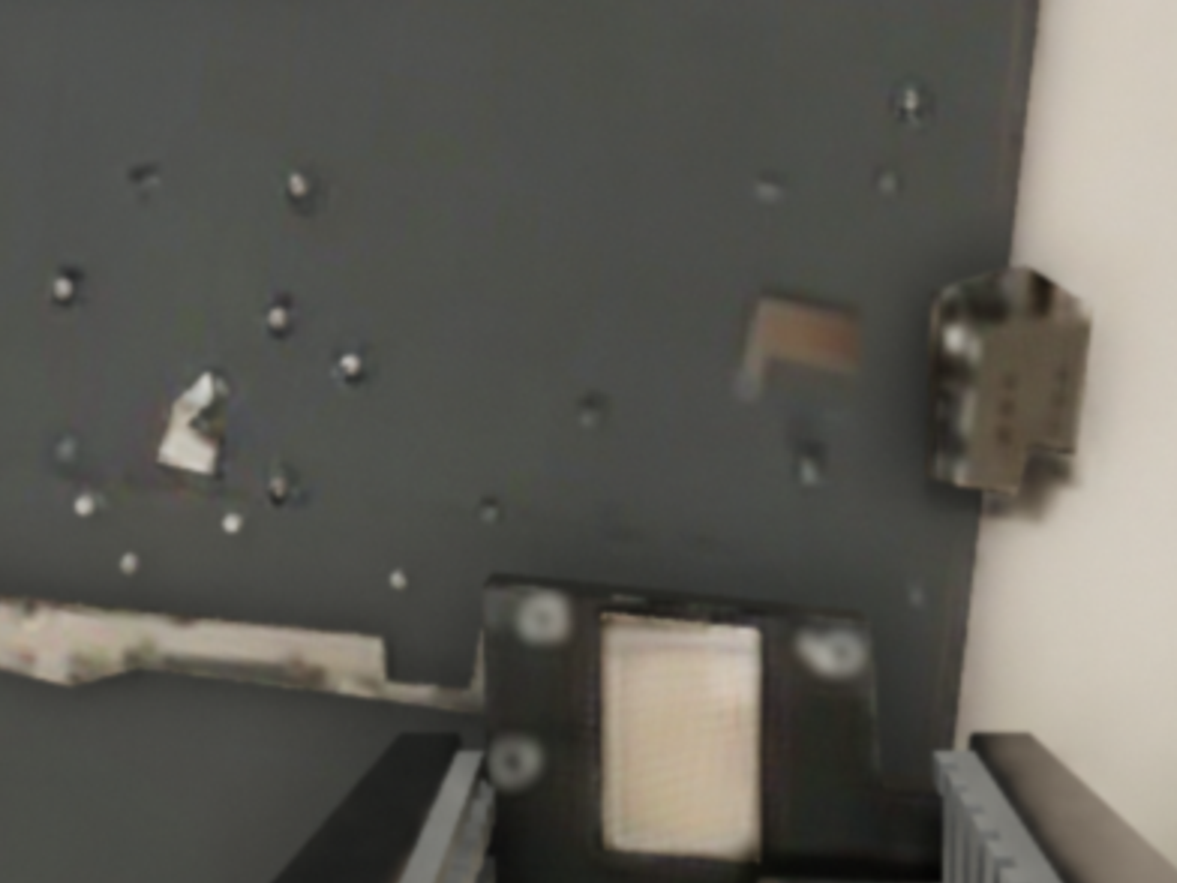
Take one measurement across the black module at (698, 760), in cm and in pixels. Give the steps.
Actual size ≈ 3.3 cm
Endpoints: (486, 741), (933, 782)
Apparent size = √((933 - 486)² + (782 - 741)²) = 449 px
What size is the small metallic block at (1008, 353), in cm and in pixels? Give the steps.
Actual size ≈ 2.2 cm
Endpoints: (998, 492), (1015, 264)
Apparent size = √((1015 - 998)² + (492 - 264)²) = 229 px
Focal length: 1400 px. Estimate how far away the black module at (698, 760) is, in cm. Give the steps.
Depth = focal length × actual size / apparent size = 1400 × 3.3 / 449 = 10.3 cm
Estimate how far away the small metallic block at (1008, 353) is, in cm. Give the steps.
Depth = focal length × actual size / apparent size = 1400 × 2.2 / 229 = 13.4 cm
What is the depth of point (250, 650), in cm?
13.9
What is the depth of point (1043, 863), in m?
0.083
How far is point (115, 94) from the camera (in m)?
0.139
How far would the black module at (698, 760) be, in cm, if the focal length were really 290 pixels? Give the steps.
Depth = focal length × actual size / apparent size = 290 × 3.3 / 449 = 2.1 cm
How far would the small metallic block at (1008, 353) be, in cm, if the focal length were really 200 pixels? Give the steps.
Depth = focal length × actual size / apparent size = 200 × 2.2 / 229 = 1.9 cm
